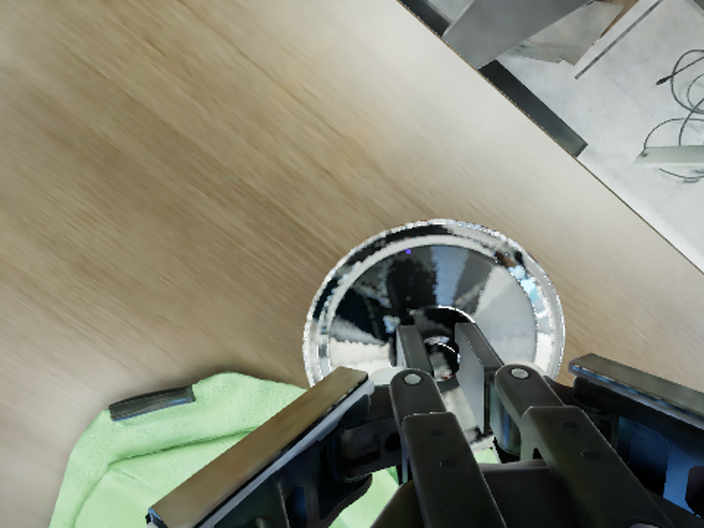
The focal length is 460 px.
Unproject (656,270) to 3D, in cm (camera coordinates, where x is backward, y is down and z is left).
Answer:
(-23.3, 0.3, -15.6)

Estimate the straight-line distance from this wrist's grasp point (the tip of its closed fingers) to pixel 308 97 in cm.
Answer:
12.6

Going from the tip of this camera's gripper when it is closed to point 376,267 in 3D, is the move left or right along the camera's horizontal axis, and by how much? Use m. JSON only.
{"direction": "left", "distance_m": 0.022}

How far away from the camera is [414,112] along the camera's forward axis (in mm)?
212

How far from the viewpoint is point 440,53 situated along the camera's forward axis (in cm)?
20.6

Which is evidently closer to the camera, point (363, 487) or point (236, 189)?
point (363, 487)

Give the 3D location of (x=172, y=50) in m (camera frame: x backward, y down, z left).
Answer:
(-0.205, -0.095, 0.080)

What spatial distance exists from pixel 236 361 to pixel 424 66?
0.567ft

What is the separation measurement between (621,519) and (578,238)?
182mm

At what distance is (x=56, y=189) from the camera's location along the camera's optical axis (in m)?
0.22

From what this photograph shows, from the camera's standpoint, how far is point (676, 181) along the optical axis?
35.84 inches

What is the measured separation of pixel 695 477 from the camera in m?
0.10

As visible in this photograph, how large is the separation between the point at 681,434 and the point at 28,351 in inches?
10.94

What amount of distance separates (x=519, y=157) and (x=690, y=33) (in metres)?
0.91

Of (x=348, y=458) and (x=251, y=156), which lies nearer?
(x=348, y=458)

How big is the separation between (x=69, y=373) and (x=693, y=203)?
3.597 ft

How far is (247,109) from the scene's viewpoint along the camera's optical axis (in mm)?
211

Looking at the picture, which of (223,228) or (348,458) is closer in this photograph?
(348,458)

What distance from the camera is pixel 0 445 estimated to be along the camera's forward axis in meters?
0.25

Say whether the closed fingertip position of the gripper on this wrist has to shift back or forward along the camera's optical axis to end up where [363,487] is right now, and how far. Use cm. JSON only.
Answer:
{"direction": "back", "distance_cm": 5.1}

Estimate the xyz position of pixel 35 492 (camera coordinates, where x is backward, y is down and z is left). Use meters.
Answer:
(-0.262, 0.129, 0.178)

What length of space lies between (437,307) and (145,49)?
0.17m

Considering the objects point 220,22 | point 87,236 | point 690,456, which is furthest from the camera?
point 87,236

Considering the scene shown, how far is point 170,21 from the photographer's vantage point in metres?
0.20

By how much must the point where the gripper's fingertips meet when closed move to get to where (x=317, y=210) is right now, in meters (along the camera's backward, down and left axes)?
(-0.055, -0.057, 0.048)

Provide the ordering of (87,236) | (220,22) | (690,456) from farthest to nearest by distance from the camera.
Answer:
1. (87,236)
2. (220,22)
3. (690,456)

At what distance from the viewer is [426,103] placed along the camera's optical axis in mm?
212
